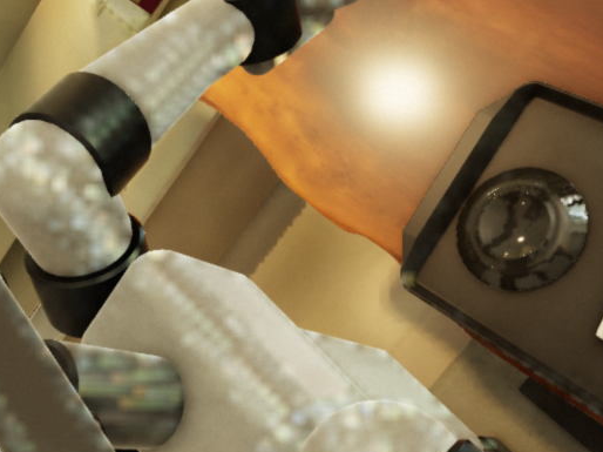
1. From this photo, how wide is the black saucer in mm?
151 mm
